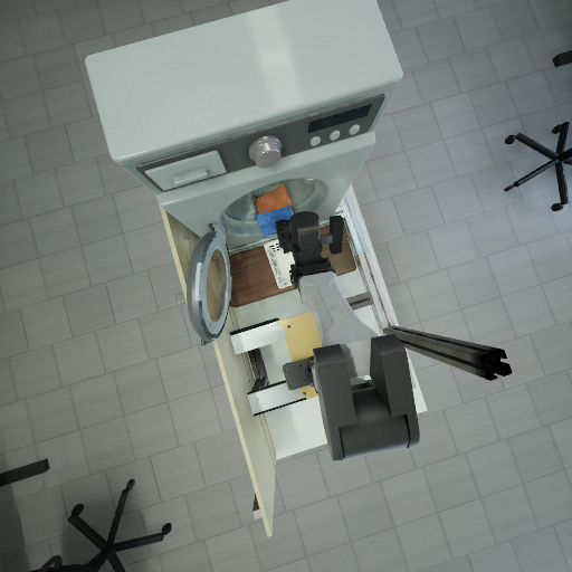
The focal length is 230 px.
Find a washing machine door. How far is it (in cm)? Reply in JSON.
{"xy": [218, 278], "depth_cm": 53.7}
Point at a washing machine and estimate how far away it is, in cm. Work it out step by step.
Position in the image: (292, 64)
Endpoints: (118, 163), (397, 86)
Span in pixels = √((397 - 118)² + (163 - 86)²) = 289 px
Actual span ≈ 37.0 cm
Depth = focal length × actual span / span in pixels = 230 × 37.0 / 289 = 29.4 cm
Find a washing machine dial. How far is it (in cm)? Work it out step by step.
Position in the image: (263, 154)
Endpoints: (249, 151), (280, 151)
Span in pixels = 280 - 249 = 31 px
Actual span ≈ 4.4 cm
Depth = focal length × actual span / span in pixels = 230 × 4.4 / 31 = 32.6 cm
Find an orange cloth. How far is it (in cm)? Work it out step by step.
Position in the image: (282, 194)
Endpoints: (255, 210), (289, 198)
Span in pixels = √((289 - 255)² + (210 - 198)²) = 36 px
Actual span ≈ 9.8 cm
Depth = focal length × actual span / span in pixels = 230 × 9.8 / 36 = 62.6 cm
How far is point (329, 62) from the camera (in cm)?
28.6
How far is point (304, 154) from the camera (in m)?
0.377
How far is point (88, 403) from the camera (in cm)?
155.1
